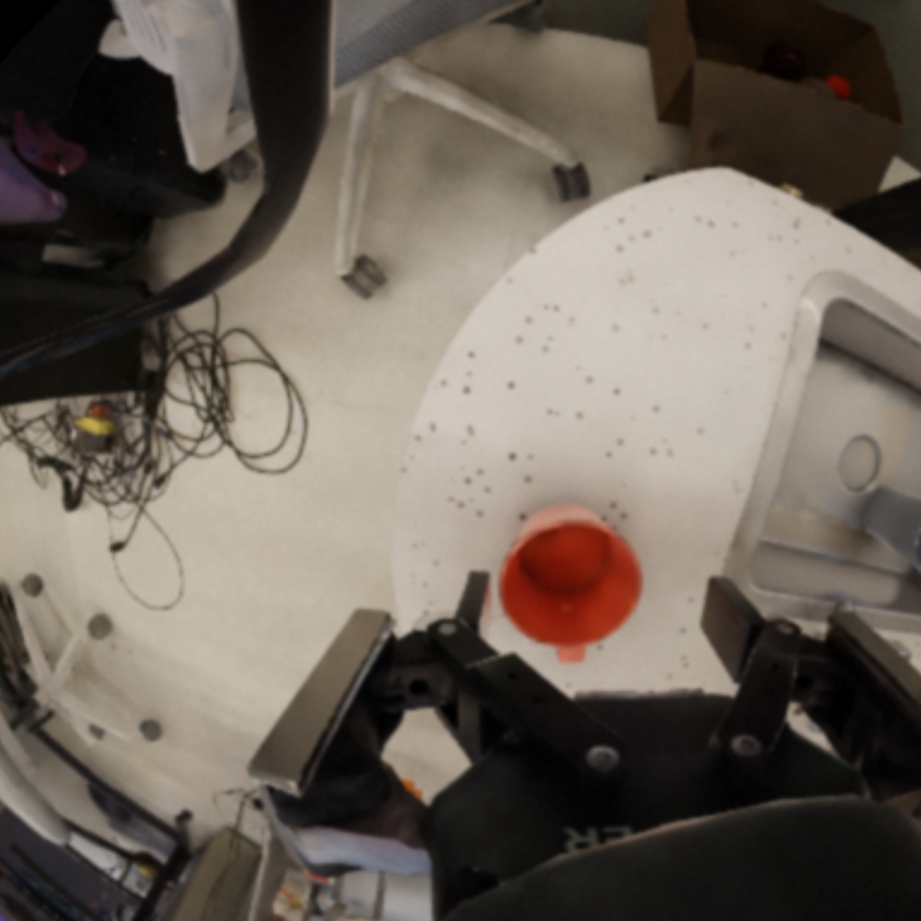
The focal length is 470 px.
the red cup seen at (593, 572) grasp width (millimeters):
58
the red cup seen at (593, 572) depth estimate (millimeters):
218
